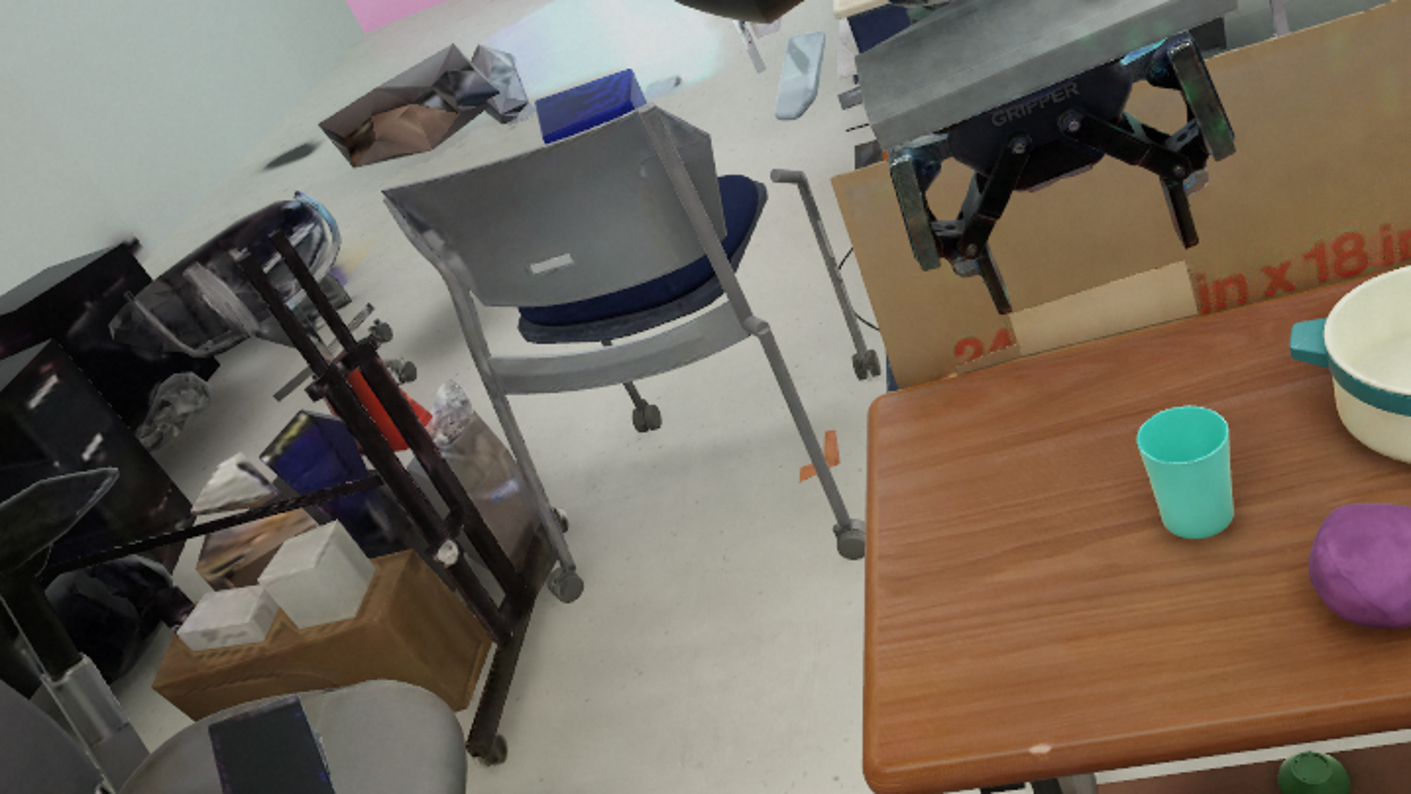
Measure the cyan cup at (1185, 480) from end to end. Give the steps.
Physical size: about 7.5 cm
Edge pixels: (1180, 407), (1189, 538)
Apparent size = sqrt((1189 - 1180)^2 + (538 - 407)^2) = 131 px
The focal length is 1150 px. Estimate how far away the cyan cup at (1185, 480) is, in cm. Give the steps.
Depth = focal length * physical size / apparent size = 1150 * 7.5 / 131 = 65.8 cm
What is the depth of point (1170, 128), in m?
0.780
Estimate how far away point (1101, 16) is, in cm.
39.8
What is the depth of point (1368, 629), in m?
0.575
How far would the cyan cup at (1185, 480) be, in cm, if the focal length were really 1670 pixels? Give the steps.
Depth = focal length * physical size / apparent size = 1670 * 7.5 / 131 = 95.6 cm
